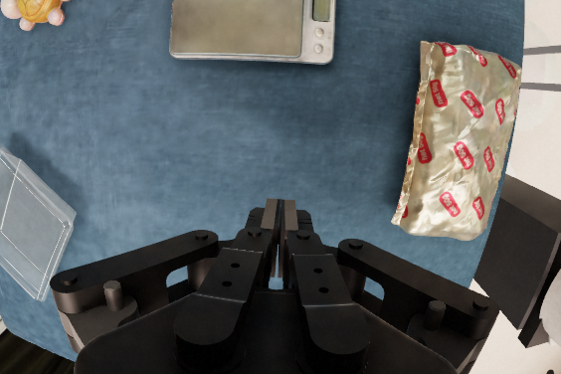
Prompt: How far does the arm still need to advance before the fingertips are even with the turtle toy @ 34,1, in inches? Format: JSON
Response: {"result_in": 3.1}

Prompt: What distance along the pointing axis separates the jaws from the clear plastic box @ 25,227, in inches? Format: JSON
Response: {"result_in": 2.9}

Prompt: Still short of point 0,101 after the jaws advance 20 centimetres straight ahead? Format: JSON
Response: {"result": false}

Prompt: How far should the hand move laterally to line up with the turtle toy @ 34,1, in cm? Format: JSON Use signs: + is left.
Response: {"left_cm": 21.4}

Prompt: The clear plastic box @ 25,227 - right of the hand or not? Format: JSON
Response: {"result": false}

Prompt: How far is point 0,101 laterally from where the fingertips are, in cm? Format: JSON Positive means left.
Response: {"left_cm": 29.5}

